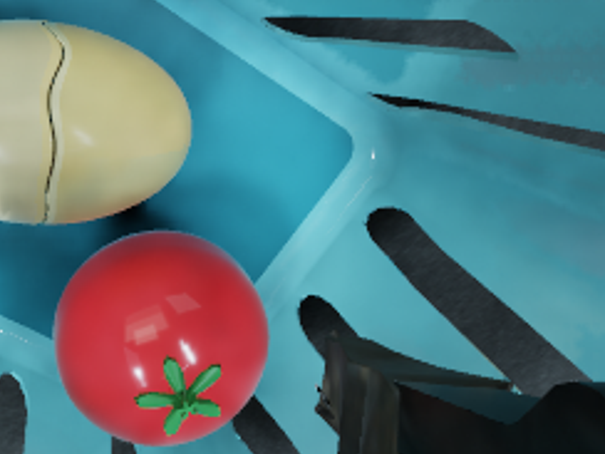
Operator: Checking: how far is the toy tomato at 127,358 from my camera right now? No need to be exact.
Robot: The depth is 18 cm.
Operator: What distance is there between the toy egg at 142,125 and the toy tomato at 127,358? No need to be exact.
Robot: I'd say 5 cm.
Operator: I'd like to know the distance between the spot at 209,301 and the spot at 308,313. No need to be exact.
Robot: Close to 7 cm.
Operator: Now find how far the spot at 48,142 is from the spot at 519,169. No need to be exact.
Robot: Just about 10 cm.
Operator: What's the range from the camera to the spot at 125,150? No need to be exact.
Robot: Around 16 cm.
Operator: Please compute the straight-line distance between the spot at 90,100 and the spot at 21,279. No need to be exact.
Robot: That's roughly 7 cm.
Operator: Could you estimate how far the toy egg at 142,125 is from the camera? No need to be exact.
Robot: 16 cm from the camera.
Operator: Depth estimate for the spot at 90,100, please. No need to be exact.
Robot: 15 cm from the camera.
